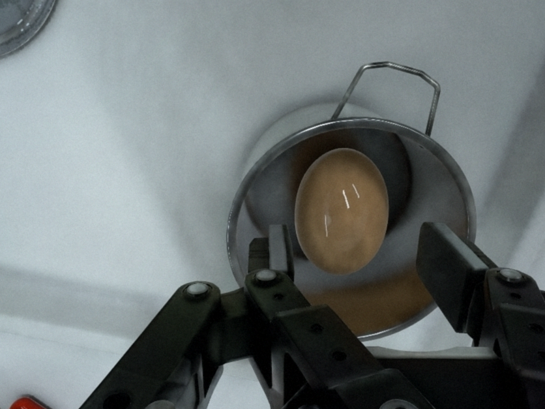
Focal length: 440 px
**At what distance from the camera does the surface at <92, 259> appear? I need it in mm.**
Around 249 mm.

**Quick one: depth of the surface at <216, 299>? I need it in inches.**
Close to 4.3 in.

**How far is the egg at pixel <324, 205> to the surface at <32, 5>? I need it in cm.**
My estimate is 16.3 cm.

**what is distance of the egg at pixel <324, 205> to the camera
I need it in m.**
0.196 m.

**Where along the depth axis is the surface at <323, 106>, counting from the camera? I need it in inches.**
Close to 8.1 in.

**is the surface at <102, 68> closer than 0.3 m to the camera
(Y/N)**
Y

